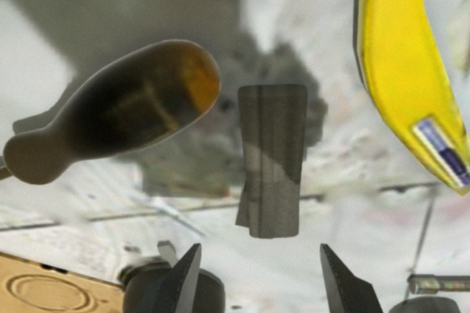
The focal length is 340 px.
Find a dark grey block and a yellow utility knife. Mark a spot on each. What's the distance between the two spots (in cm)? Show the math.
Dark grey block: pixel (280, 154), depth ≈ 16.8 cm
Yellow utility knife: pixel (397, 91), depth ≈ 14.3 cm
Offset in the image plane ≈ 5.3 cm
Depth offset = 16.8 − 14.3 = 2.5 cm
Distance = √(offset in the image plane² + depth offset²) = √(5.3² + 2.5²) = 5.9 cm
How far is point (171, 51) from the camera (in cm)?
12.2
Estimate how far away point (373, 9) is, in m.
0.120
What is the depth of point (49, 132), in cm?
14.7
